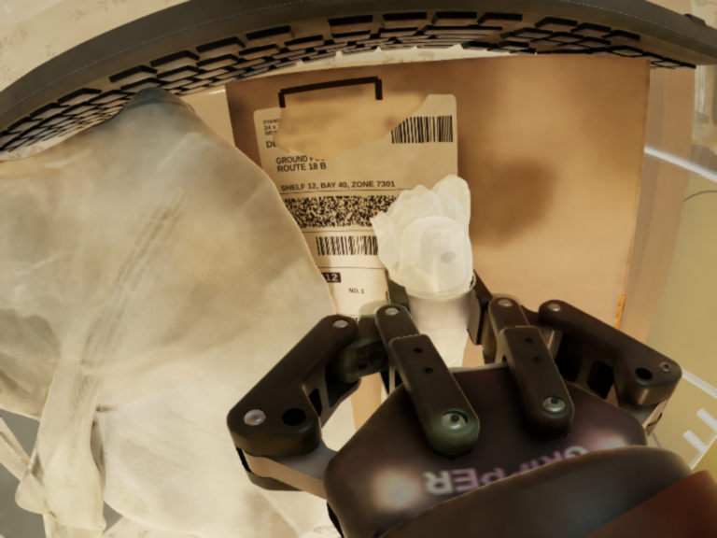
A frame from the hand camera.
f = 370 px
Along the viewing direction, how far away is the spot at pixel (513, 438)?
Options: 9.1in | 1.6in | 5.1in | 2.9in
2.9in
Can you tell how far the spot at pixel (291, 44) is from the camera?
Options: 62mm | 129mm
129mm
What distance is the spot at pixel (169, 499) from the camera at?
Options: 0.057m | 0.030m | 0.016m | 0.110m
0.110m
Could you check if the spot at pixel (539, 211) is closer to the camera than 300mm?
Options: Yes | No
Yes
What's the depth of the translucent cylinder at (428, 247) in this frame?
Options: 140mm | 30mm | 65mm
140mm
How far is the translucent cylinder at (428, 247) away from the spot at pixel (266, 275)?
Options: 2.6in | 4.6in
2.6in
